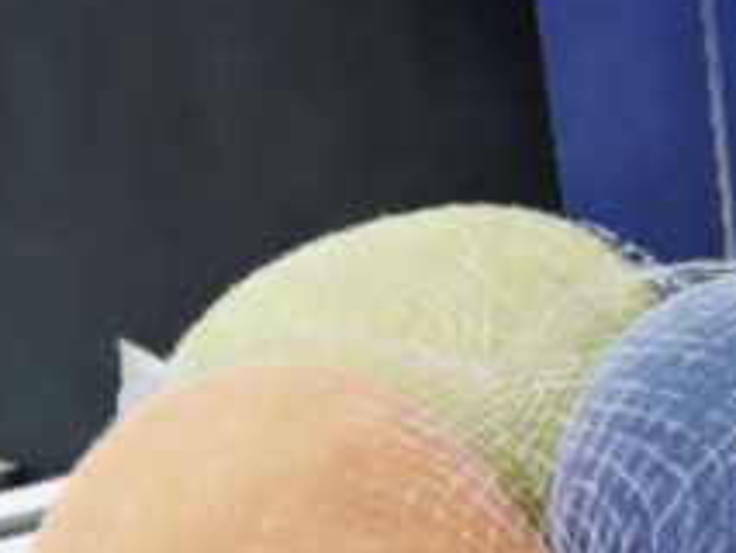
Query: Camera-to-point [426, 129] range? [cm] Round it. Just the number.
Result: 91
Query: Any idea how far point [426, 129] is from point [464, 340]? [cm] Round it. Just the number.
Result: 10
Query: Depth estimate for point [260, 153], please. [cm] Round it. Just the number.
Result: 90
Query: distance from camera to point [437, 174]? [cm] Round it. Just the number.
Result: 91
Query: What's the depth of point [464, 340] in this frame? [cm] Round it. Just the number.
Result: 81
